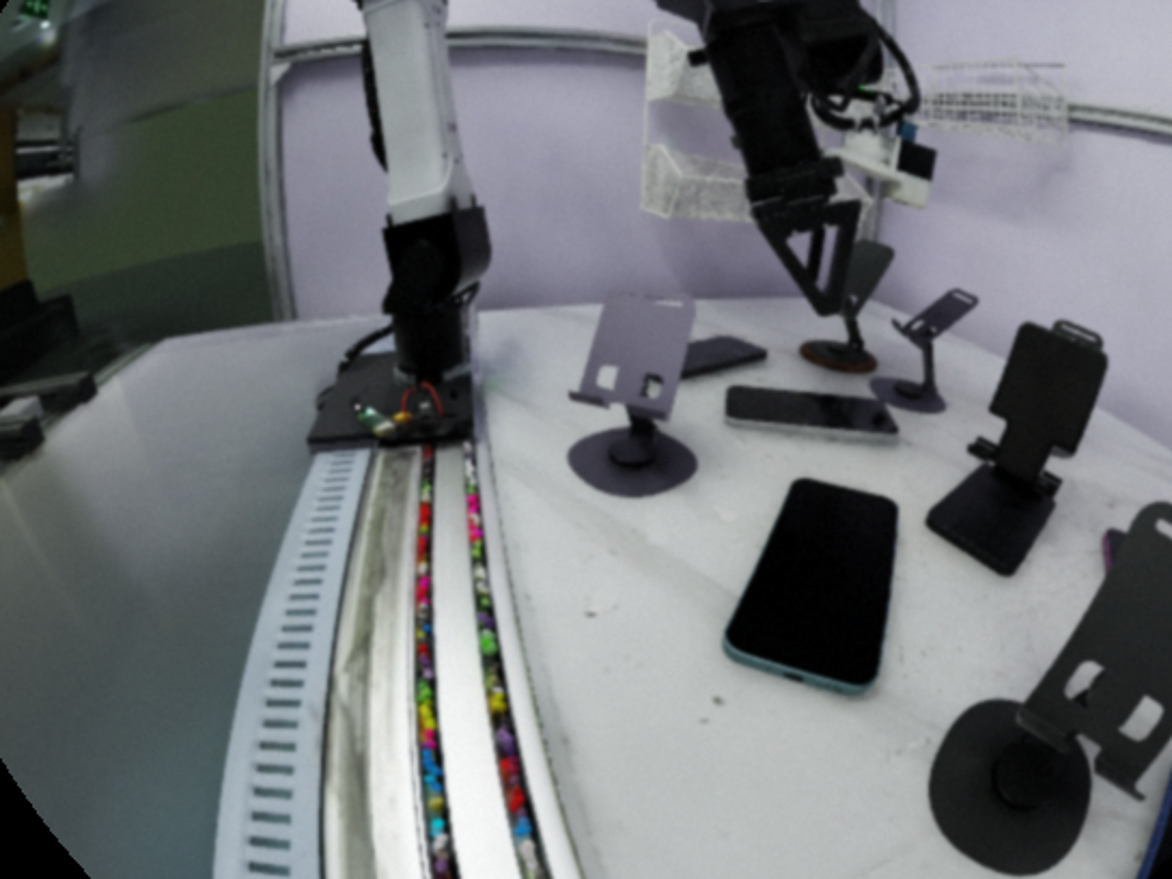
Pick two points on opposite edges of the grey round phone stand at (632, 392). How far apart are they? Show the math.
Actual size ≈ 13.3 cm
Edges: (632, 284), (632, 497)
Size in pixels = 497 - 284 = 213 px
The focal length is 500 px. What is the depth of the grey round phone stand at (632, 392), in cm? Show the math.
Distance = focal length · actual size / size in pixels = 500 · 13.3 / 213 = 31.2 cm
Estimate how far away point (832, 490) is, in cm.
28.5
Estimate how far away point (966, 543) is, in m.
0.236
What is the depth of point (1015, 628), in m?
0.181
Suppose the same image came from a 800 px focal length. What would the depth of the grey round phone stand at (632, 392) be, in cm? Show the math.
Distance = focal length · actual size / size in pixels = 800 · 13.3 / 213 = 50.0 cm
